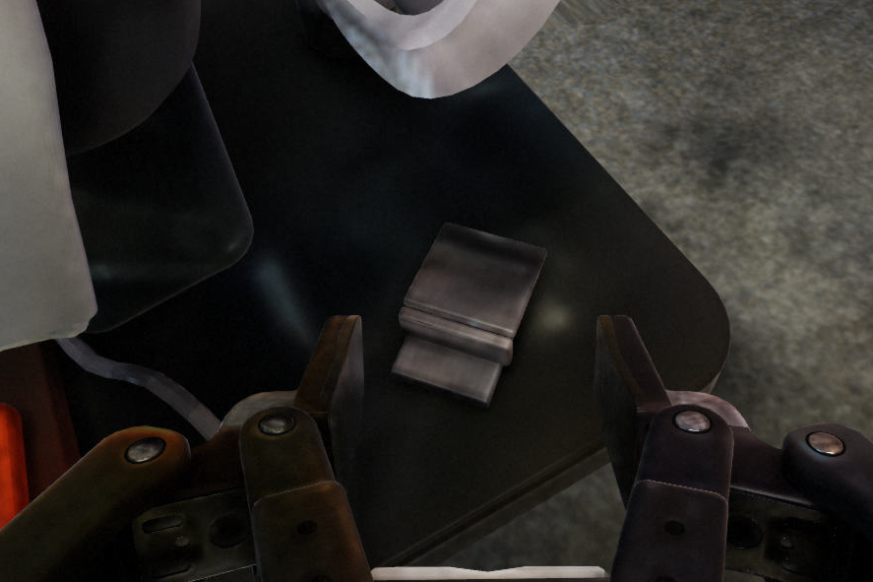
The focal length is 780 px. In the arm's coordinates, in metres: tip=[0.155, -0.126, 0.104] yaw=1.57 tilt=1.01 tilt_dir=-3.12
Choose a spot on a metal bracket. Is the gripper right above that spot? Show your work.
Metal bracket: at (467, 287)
Where the gripper would land: (481, 433)
Error right in the image ~ -0.003 m
Error up in the image ~ 0.036 m
Image right, in the arm's axes = (cos(yaw), sin(yaw)) = (cos(1.57), sin(1.57)) = (0.001, 1.000)
Image up, in the arm's axes = (-sin(yaw), cos(yaw)) = (-1.000, 0.001)
Move = error right * image right + error up * image up = -0.003 * (0.001, 1.000) + 0.036 * (-1.000, 0.001) = (-0.036, -0.003) m
Goal = tip + move = (0.155, -0.126) + (-0.036, -0.003) = (0.119, -0.129) m
Length of the move = sqrt((-0.036)**2 + (-0.003)**2) = 0.036 m
Lined up (within 0.02 m)? 0.036 >= 0.02, so no
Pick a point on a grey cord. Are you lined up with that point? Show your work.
Grey cord: at (79, 350)
Where the gripper would land: (481, 433)
Error right in the image ~ -0.106 m
Error up in the image ~ 0.019 m
Image right, in the arm's axes = (cos(yaw), sin(yaw)) = (cos(1.57), sin(1.57)) = (0.001, 1.000)
Image up, in the arm's axes = (-sin(yaw), cos(yaw)) = (-1.000, 0.001)
Move = error right * image right + error up * image up = -0.106 * (0.001, 1.000) + 0.019 * (-1.000, 0.001) = (-0.019, -0.106) m
Goal = tip + move = (0.155, -0.126) + (-0.019, -0.106) = (0.136, -0.232) m
Length of the move = sqrt((-0.019)**2 + (-0.106)**2) = 0.108 m
Lined up (within 0.02 m)? 0.108 >= 0.02, so no
